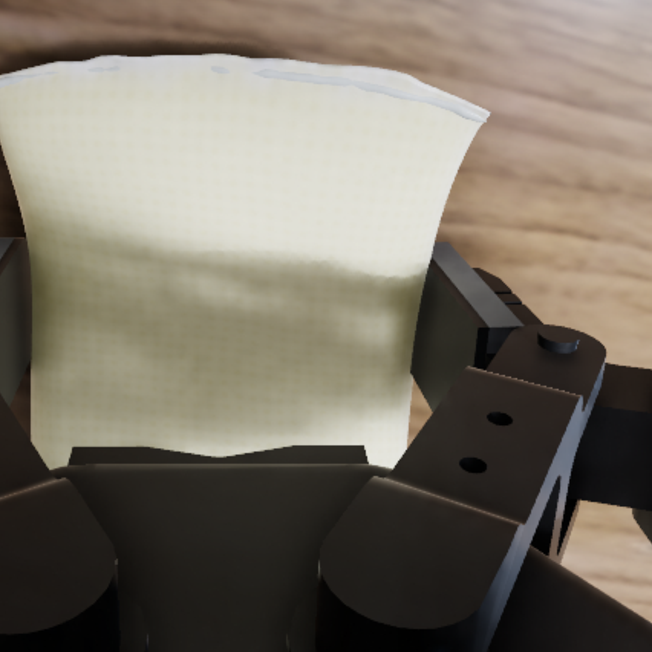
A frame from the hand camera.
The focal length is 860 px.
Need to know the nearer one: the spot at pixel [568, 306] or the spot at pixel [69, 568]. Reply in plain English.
When the spot at pixel [568, 306] and the spot at pixel [69, 568] are compared by distance to the camera, the closer is the spot at pixel [69, 568].
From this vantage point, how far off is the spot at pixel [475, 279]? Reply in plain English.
In camera coordinates, the spot at pixel [475, 279] has a depth of 13.5 cm.
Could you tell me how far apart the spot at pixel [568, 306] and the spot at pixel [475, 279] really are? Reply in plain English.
Straight-line distance, the spot at pixel [568, 306] to the spot at pixel [475, 279]: 4.7 cm.
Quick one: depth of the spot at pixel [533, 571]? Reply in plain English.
The distance between the camera and the spot at pixel [533, 571] comes out to 7.7 cm.
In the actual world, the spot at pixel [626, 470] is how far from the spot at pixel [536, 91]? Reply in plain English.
The distance of the spot at pixel [626, 470] from the spot at pixel [536, 91] is about 7.3 cm.
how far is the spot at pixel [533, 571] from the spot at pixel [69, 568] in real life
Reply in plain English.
The segment joining the spot at pixel [69, 568] and the spot at pixel [533, 571] has a length of 3.9 cm.
